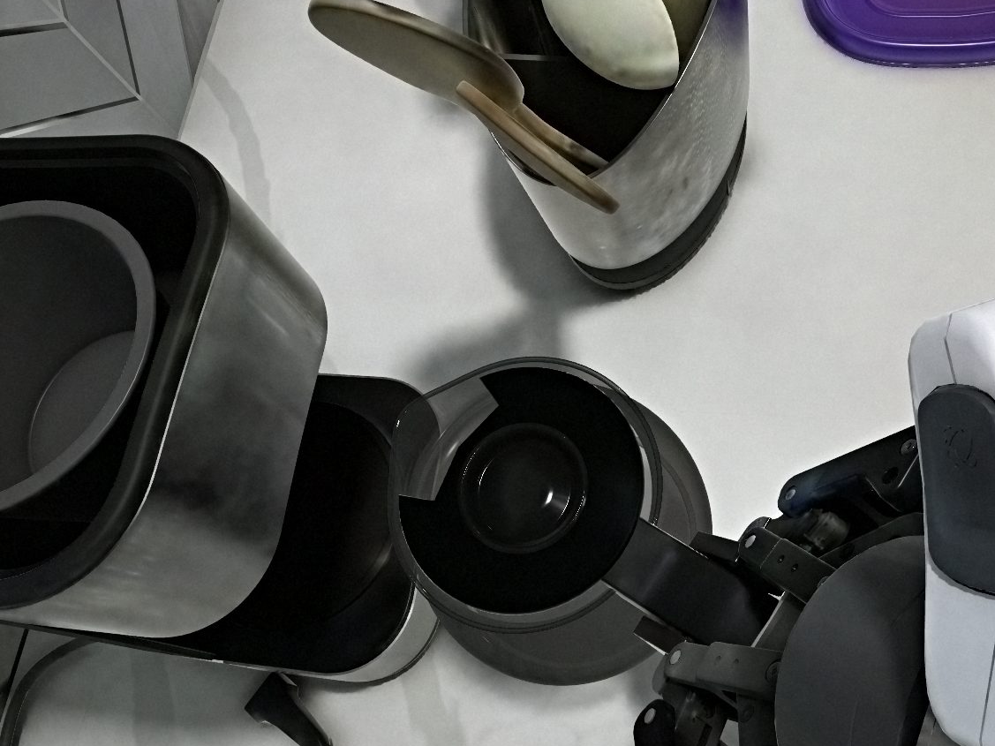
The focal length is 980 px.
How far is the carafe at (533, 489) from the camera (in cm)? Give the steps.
Actual size ≈ 13.0 cm
Edge pixels: (464, 375), (639, 663)
Size in the image = √((639 − 464)² + (663 − 375)²) = 337 px
Depth = focal length × actual size / size in the image = 980 × 13.0 / 337 = 37.8 cm
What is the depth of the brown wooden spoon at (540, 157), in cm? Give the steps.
Actual size ≈ 5.2 cm
Edge pixels: (455, 90), (612, 214)
Size in the image = √((612 − 455)² + (214 − 90)²) = 200 px
Depth = focal length × actual size / size in the image = 980 × 5.2 / 200 = 25.5 cm
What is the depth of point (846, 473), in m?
0.284
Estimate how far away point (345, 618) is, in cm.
44.0
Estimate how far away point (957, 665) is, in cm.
15.1
